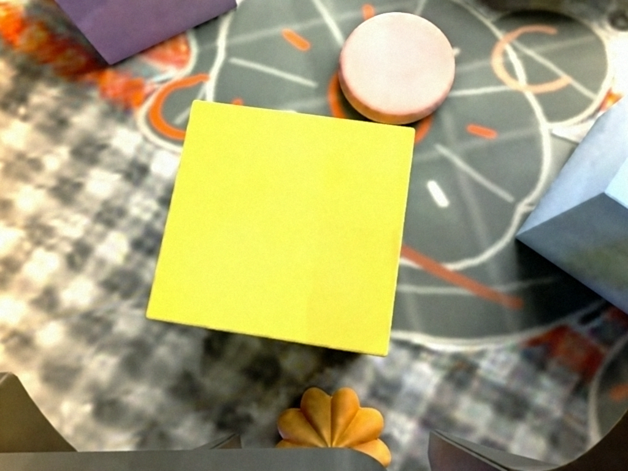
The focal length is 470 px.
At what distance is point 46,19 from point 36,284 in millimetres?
114

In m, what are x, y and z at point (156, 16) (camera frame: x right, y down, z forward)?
(-0.062, -0.086, 0.183)

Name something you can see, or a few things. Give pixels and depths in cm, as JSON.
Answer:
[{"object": "pink cookie", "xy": [400, 53], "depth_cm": 18.2}, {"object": "yellow cube", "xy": [301, 227], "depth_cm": 12.0}]

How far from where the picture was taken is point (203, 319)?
0.117m

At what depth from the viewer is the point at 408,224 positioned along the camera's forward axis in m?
0.178

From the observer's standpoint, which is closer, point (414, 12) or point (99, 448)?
point (99, 448)

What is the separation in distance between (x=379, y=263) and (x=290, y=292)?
24 mm

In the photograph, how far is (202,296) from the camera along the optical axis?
0.118 meters

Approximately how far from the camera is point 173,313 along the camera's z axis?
118 mm

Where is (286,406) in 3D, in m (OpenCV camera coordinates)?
(-0.010, 0.061, 0.168)

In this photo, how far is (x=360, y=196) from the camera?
0.398 ft

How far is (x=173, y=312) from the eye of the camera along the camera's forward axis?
4.63 inches

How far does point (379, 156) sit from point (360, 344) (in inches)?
1.92

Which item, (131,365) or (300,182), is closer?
(300,182)

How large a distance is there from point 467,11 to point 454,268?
10.8 centimetres

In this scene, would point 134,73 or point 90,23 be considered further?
point 134,73

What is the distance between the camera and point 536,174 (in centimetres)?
18.1

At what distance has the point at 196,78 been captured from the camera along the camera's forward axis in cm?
19.5
